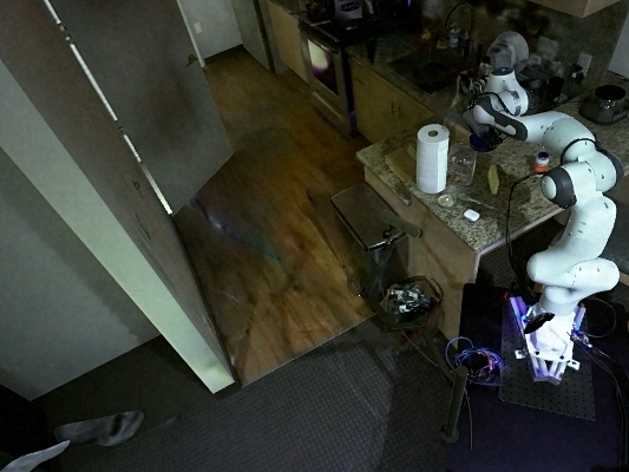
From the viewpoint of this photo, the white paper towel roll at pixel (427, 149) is 1.81 m away.
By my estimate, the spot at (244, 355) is 2.68 m from the camera.
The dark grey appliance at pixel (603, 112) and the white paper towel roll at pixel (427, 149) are 0.94 m apart.
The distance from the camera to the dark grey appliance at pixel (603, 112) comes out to 2.05 m.
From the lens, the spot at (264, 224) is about 3.40 m away.
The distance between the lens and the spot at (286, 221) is 3.39 m.
